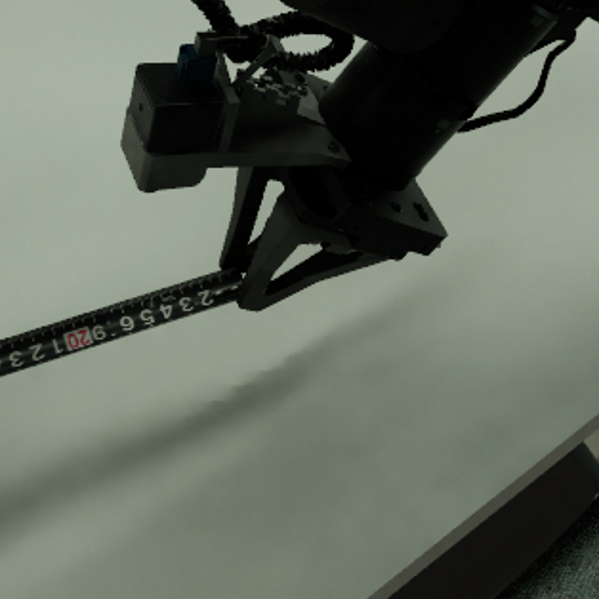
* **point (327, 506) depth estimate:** 58.3 cm
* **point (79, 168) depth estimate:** 71.1 cm
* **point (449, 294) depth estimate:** 65.1 cm
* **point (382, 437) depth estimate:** 60.3 cm
